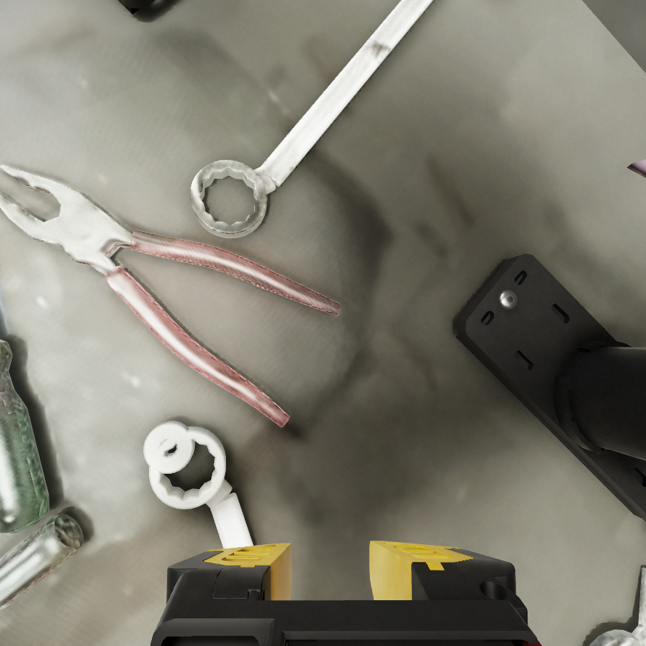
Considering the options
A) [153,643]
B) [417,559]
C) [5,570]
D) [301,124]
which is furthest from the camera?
[301,124]

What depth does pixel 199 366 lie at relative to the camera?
215mm

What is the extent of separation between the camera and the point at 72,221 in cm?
20.7

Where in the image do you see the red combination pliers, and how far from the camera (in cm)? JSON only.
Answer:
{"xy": [96, 245], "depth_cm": 20.9}

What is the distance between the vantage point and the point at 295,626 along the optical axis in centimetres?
7.4

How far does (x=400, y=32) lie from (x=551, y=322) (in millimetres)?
213

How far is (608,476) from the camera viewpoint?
257 millimetres

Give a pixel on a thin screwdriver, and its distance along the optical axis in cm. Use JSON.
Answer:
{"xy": [14, 576], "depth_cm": 18.5}

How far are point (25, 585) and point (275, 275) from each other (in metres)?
0.192

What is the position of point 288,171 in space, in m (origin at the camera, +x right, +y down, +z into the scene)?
(-0.021, -0.093, 0.237)

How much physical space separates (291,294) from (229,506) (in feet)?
0.401

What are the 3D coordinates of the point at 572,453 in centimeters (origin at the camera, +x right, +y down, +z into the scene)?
(16.9, 8.7, 27.6)

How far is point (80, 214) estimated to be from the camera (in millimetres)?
208

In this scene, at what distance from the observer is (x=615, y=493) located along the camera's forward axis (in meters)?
0.277

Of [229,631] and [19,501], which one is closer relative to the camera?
[229,631]

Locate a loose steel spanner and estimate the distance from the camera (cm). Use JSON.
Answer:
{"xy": [324, 113], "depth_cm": 24.3}

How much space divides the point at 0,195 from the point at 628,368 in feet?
1.128

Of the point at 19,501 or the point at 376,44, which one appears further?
the point at 376,44

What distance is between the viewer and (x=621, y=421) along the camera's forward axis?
212 millimetres

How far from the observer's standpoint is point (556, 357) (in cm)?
25.2
